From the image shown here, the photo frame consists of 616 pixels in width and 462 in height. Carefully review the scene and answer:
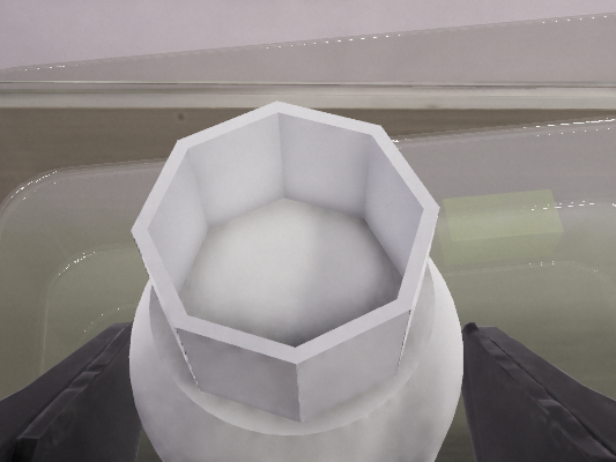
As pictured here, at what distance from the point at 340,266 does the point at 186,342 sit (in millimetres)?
25

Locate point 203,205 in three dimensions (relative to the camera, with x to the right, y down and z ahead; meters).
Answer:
(-0.012, -0.003, 0.087)

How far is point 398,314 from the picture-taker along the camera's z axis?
0.224 feet

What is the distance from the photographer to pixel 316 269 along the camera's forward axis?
3.50 inches

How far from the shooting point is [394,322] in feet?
0.228

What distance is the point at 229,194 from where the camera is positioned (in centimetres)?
8.8

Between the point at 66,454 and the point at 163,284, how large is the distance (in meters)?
0.046

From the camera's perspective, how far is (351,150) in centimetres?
8.2

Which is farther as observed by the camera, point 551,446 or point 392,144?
point 551,446

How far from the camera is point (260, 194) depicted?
0.091 metres

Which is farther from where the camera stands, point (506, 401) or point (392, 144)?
point (506, 401)

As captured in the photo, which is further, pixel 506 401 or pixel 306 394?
pixel 506 401

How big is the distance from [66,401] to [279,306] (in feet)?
0.125

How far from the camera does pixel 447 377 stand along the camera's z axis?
0.295ft

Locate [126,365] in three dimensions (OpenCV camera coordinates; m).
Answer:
(-0.031, 0.023, 0.134)

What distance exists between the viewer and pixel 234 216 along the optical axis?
0.092 meters
